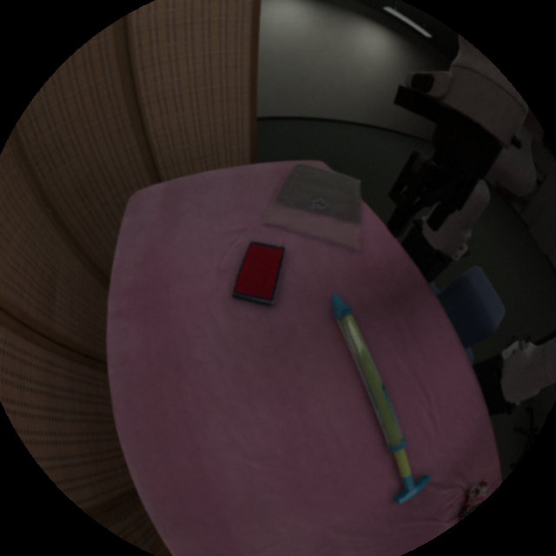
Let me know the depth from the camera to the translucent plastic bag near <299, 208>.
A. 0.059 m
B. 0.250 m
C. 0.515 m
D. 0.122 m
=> C
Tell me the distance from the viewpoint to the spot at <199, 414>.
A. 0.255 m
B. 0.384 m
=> A
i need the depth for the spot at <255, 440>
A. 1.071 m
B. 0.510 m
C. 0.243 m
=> C
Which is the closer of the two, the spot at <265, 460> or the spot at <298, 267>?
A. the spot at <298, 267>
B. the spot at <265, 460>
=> B
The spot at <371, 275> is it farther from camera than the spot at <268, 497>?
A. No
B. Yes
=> B
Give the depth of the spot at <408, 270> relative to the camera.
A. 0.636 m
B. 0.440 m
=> B
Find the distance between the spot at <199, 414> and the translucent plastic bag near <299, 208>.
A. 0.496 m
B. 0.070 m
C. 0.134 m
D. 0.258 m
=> A
